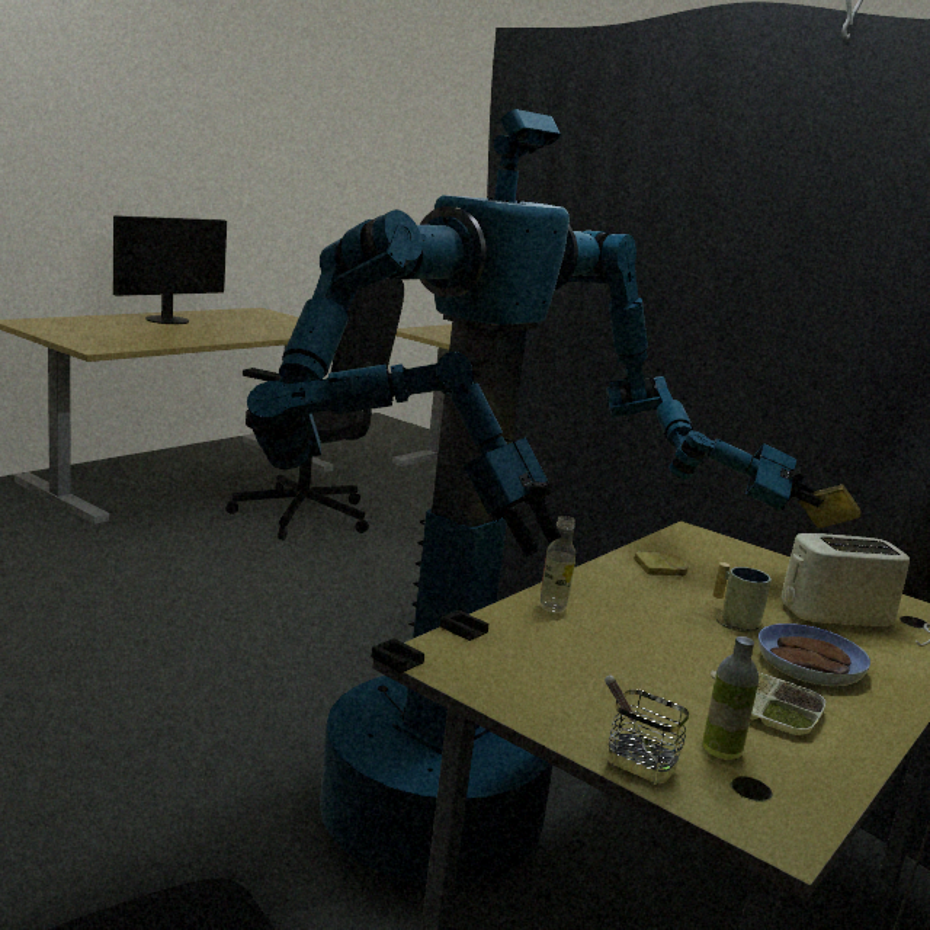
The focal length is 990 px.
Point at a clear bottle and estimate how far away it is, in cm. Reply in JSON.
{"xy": [557, 555], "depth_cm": 199.1}
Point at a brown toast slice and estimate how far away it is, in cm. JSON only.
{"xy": [831, 512], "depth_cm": 226.3}
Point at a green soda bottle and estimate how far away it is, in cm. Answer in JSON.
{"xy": [737, 689], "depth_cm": 153.2}
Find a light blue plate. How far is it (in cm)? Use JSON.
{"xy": [798, 673], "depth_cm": 184.4}
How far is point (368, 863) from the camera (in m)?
2.256
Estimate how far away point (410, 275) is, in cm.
186.0
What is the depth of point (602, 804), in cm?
266.7
